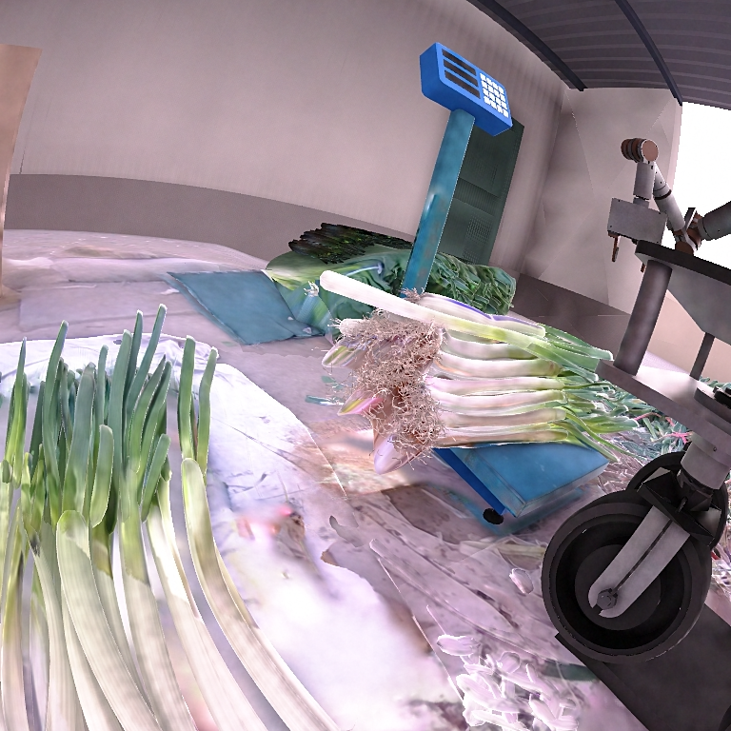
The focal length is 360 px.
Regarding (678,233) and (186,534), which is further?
(678,233)

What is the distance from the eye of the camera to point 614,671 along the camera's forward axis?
22.2cm

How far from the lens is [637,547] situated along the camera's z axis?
0.22m

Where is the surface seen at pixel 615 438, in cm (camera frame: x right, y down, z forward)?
(78.4, 22.8, 94.1)

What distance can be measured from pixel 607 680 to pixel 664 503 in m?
0.23

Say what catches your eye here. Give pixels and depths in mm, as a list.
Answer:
- long leafy vegetable (155, 645): 166 mm
- blue platform scale (472, 88): 650 mm
- teal sheet (262, 310): 1120 mm

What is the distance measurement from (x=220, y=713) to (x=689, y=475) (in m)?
0.40

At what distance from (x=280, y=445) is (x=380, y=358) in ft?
0.75

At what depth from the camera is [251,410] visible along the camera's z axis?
619mm

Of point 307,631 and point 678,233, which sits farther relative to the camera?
point 678,233

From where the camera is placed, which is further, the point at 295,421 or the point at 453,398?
the point at 295,421

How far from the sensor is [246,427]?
1.853 ft

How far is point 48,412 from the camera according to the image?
31.9cm

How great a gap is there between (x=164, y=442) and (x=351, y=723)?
35.0cm

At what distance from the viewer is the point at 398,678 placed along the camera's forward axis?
23.9 centimetres

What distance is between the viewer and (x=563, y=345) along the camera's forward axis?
58.5 centimetres

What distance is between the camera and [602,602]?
0.23 meters

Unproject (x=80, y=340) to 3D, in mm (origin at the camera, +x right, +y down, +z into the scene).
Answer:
(-635, -56, 637)
